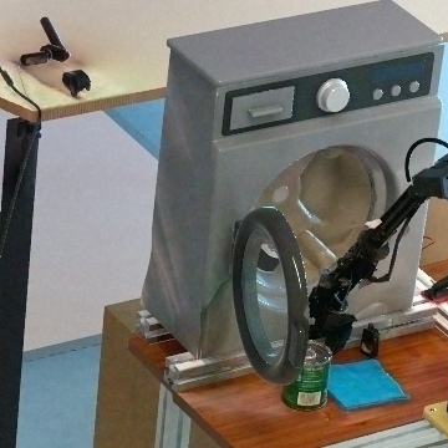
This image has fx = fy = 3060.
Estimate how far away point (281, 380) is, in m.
4.20
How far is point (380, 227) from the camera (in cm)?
430.4
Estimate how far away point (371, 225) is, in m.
4.33
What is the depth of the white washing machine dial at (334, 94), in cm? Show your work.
Actual size ≈ 5.0 cm
Opposite edges: (321, 108), (345, 83)
Size in the image = sqrt((345 - 321)^2 + (108 - 83)^2) = 35 px
Distance = focal length * actual size / size in the image = 3060 * 5.0 / 35 = 437.1 cm
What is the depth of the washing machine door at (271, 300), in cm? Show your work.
Actual size ≈ 24.5 cm
Opposite edges: (253, 210), (288, 384)
Size in the image = sqrt((288 - 253)^2 + (384 - 210)^2) = 177 px
Distance = focal length * actual size / size in the image = 3060 * 24.5 / 177 = 423.6 cm
